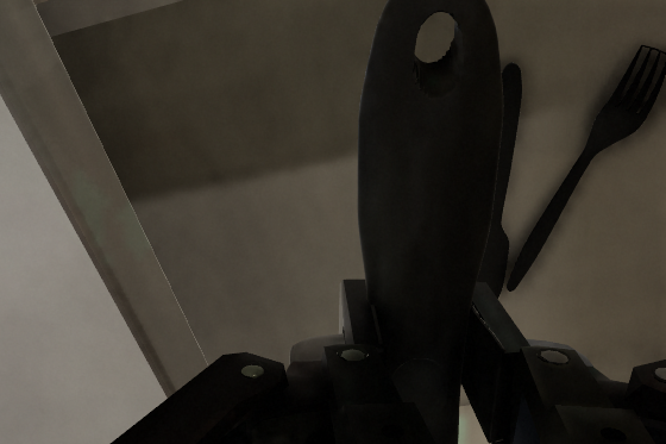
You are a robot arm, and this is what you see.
[request] fingertips to the black plastic fork, full move in tool frame pls
[reply] right by 12.6 cm, up by 1.9 cm and forward by 18.1 cm
